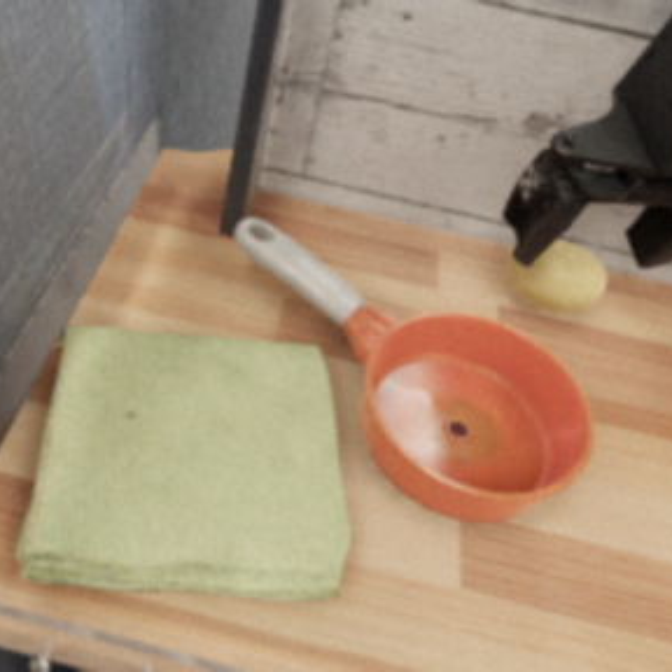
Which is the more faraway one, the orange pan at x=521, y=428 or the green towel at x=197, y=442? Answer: The orange pan
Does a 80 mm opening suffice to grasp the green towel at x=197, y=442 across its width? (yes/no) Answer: No
